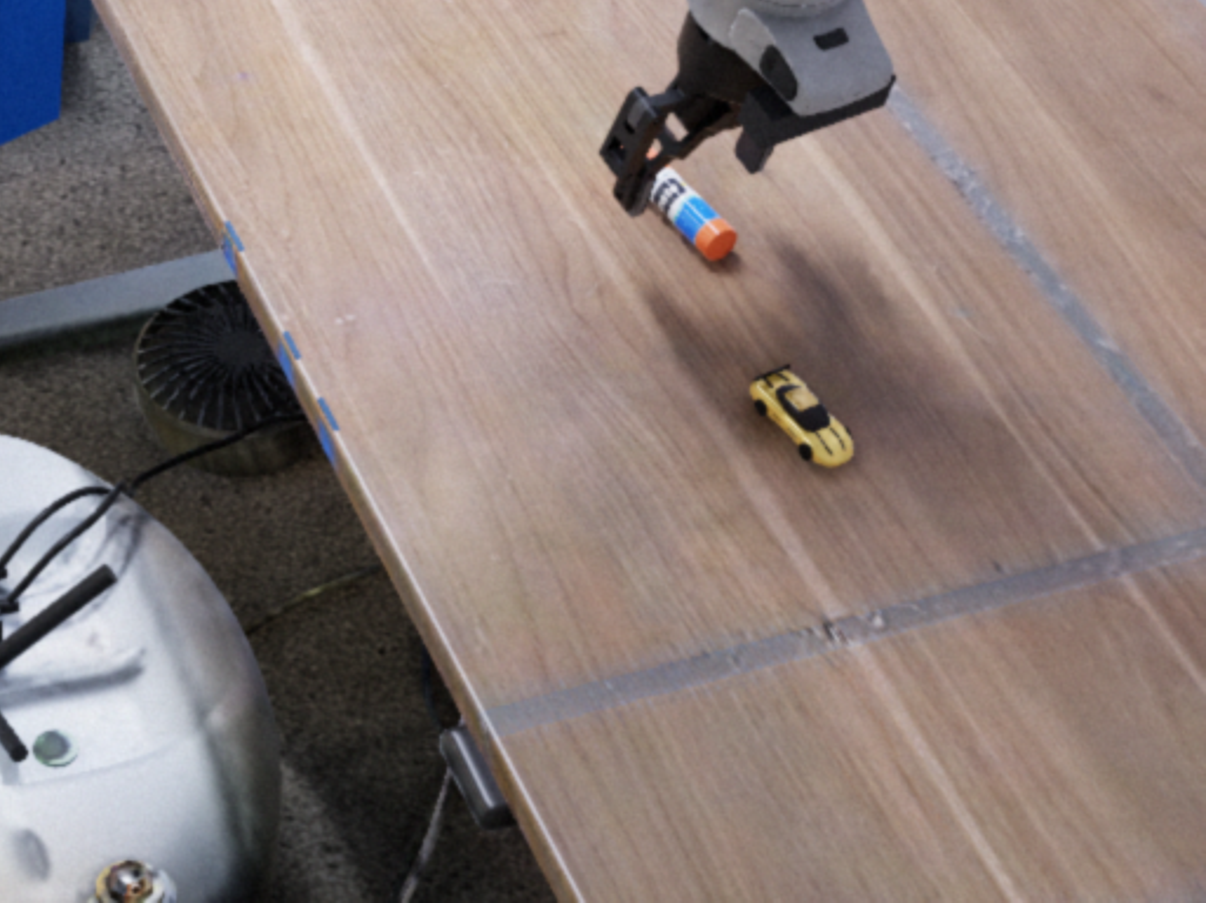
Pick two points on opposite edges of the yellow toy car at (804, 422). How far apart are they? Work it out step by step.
Real size: about 7.3 cm
Opposite edges: (761, 376), (841, 462)
Size in pixels = sqrt((841 - 761)^2 + (462 - 376)^2) = 117 px
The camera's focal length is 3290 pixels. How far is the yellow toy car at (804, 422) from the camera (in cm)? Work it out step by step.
Distance from the camera = focal length * real size / size in pixels = 3290 * 7.3 / 117 = 205.3 cm
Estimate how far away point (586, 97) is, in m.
2.17
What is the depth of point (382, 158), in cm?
210.3
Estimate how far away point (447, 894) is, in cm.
273.0
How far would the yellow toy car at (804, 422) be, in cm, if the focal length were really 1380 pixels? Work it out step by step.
Distance from the camera = focal length * real size / size in pixels = 1380 * 7.3 / 117 = 86.1 cm
